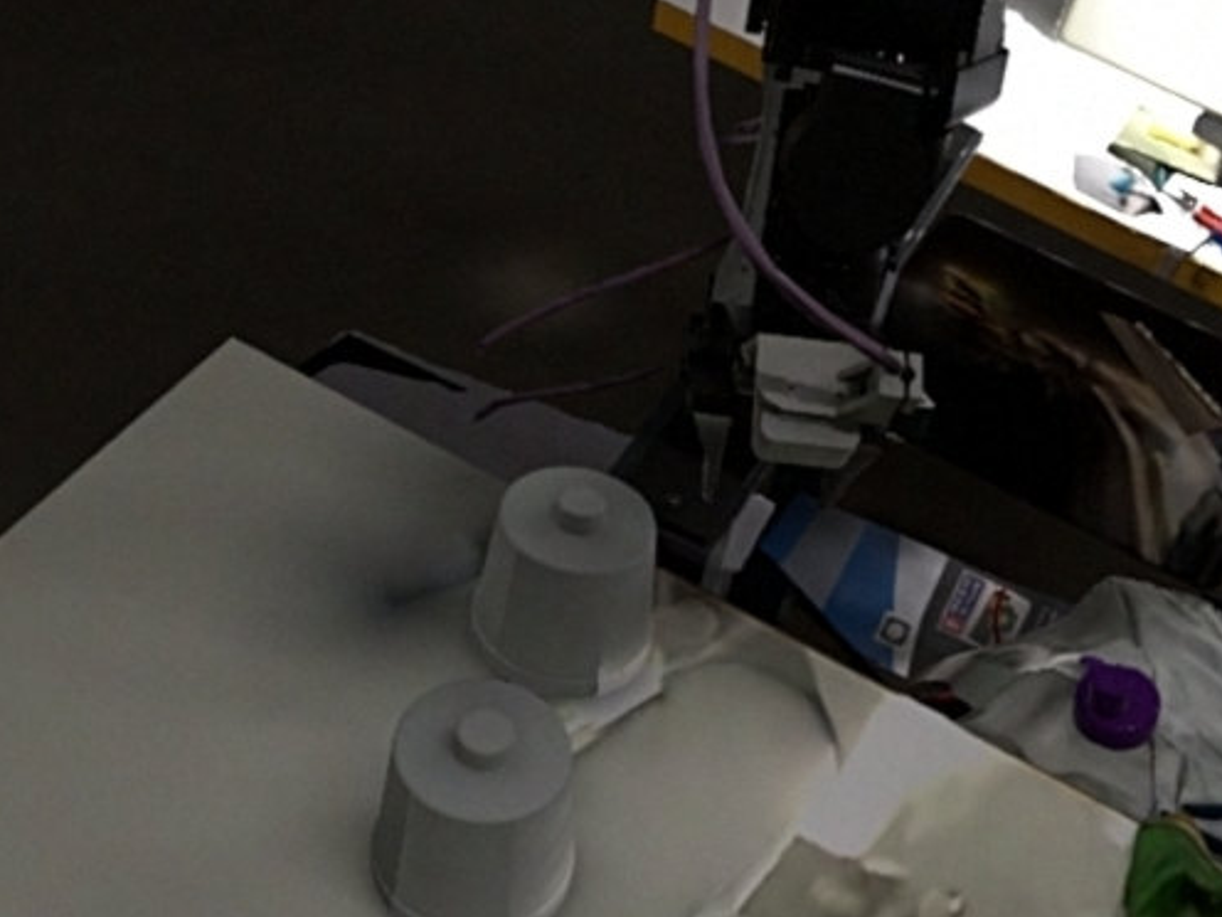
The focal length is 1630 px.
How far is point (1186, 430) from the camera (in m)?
1.689
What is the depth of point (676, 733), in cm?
111.2
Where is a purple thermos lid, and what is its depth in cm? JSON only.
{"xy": [1107, 718], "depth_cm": 122.7}
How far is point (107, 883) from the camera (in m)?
0.974
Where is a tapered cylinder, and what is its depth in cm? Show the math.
Location: (449, 829)
Opposite edges: (380, 813), (571, 813)
Span in the image = 571 - 380 = 191 px
Actual span ≈ 11.1 cm
Depth = focal length × actual span / span in the image = 1630 × 11.1 / 191 = 94.7 cm
